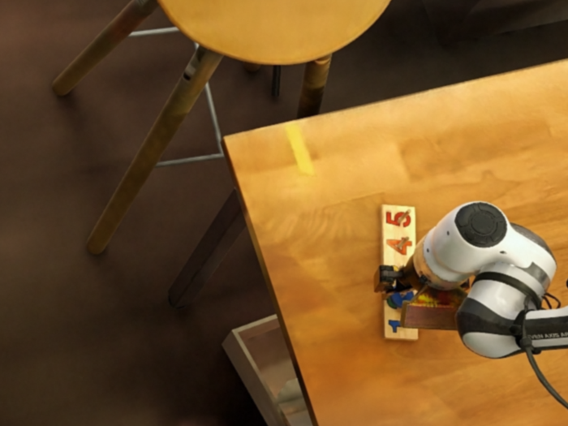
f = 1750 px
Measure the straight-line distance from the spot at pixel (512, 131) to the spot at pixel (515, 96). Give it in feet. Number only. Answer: 0.2
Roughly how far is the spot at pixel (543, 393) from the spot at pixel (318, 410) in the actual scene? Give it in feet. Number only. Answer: 1.2
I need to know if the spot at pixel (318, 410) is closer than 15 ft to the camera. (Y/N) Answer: Y
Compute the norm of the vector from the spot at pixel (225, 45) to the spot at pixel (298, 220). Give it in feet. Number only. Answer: 1.0
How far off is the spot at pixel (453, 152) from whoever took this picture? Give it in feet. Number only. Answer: 9.3
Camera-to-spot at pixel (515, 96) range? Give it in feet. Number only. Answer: 9.5
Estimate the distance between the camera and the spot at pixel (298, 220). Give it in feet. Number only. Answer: 8.9
